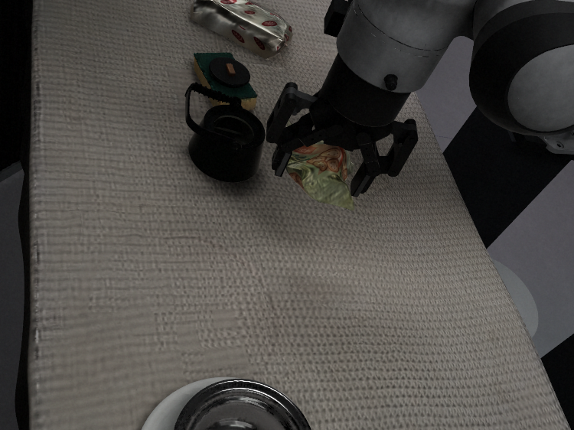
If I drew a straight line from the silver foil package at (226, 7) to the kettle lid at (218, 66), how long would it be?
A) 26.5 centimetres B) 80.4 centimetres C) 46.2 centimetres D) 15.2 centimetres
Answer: D
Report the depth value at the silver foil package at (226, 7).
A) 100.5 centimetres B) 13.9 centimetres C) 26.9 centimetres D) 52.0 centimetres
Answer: A
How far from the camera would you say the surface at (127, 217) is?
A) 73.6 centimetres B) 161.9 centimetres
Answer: A
